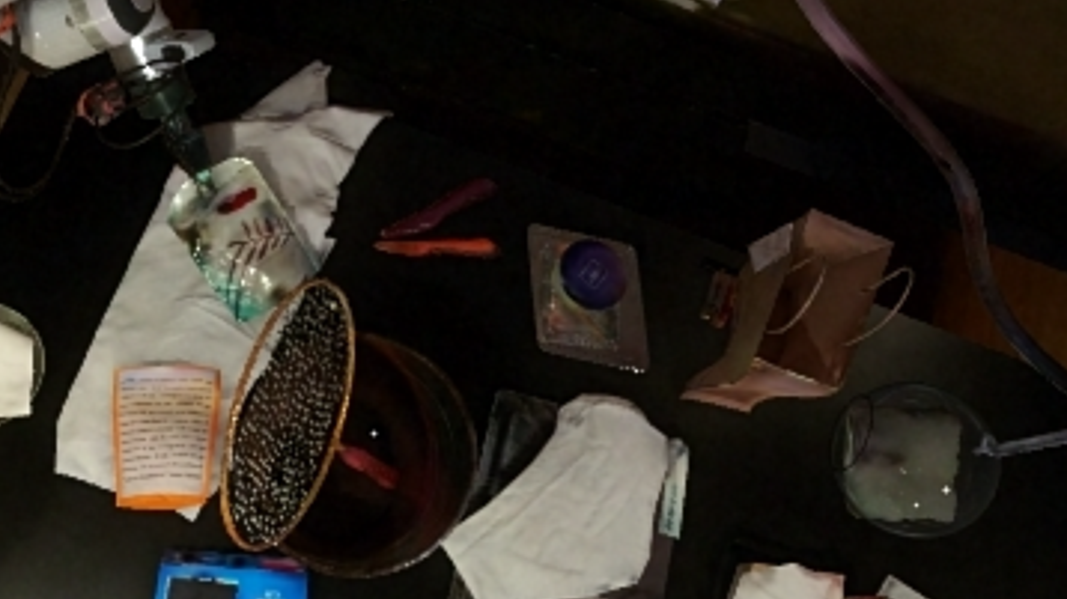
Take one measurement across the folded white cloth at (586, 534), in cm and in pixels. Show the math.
True size ≈ 19.8 cm
Endpoints: (519, 474), (637, 579)
Size in pixels = √((637 − 519)² + (579 − 474)²) = 158 px
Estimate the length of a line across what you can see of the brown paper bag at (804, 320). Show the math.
True size ≈ 24.5 cm
Endpoints: (770, 396), (849, 223)
Size in pixels = √((849 − 770)² + (396 − 223)²) = 190 px
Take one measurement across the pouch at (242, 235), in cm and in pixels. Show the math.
True size ≈ 14.3 cm
Endpoints: (197, 267), (282, 208)
Size in pixels = √((282 − 197)² + (267 − 208)²) = 103 px
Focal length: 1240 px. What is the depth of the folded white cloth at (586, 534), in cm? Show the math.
Depth = focal length × true size / size in pixels = 1240 × 19.8 / 158 = 155.4 cm
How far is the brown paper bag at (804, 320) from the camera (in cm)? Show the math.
Depth = focal length × true size / size in pixels = 1240 × 24.5 / 190 = 159.9 cm
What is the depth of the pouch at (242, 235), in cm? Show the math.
Depth = focal length × true size / size in pixels = 1240 × 14.3 / 103 = 172.2 cm
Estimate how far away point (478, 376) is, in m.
1.741
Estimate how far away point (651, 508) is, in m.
1.615
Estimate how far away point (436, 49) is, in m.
2.231
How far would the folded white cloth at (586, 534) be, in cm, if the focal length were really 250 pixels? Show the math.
Depth = focal length × true size / size in pixels = 250 × 19.8 / 158 = 31.3 cm
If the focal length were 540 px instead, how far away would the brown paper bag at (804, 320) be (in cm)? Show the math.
Depth = focal length × true size / size in pixels = 540 × 24.5 / 190 = 69.6 cm
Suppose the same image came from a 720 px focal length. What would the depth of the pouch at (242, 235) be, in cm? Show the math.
Depth = focal length × true size / size in pixels = 720 × 14.3 / 103 = 100.0 cm
